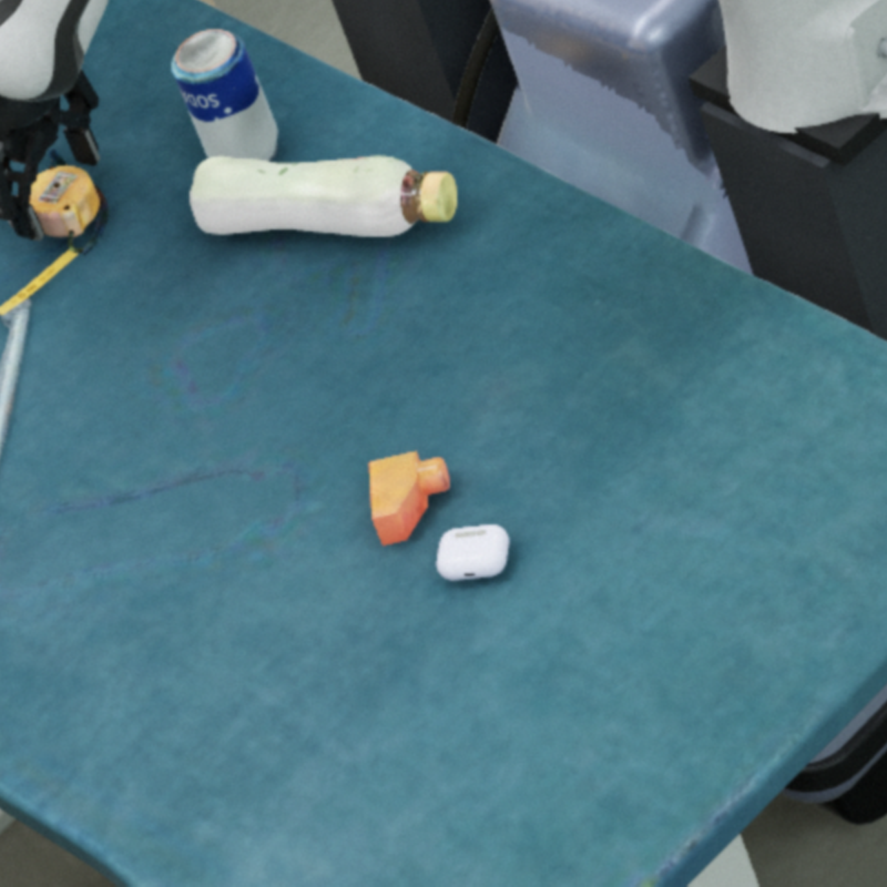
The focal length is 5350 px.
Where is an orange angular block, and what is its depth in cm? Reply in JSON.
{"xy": [410, 478], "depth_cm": 409.7}
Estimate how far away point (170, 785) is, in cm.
399.0
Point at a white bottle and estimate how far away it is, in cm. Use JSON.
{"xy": [239, 193], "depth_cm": 436.9}
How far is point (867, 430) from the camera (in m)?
4.020
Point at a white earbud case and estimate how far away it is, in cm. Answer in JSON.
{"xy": [472, 547], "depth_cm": 403.6}
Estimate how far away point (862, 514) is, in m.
3.960
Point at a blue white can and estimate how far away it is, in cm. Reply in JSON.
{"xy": [224, 75], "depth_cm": 439.7}
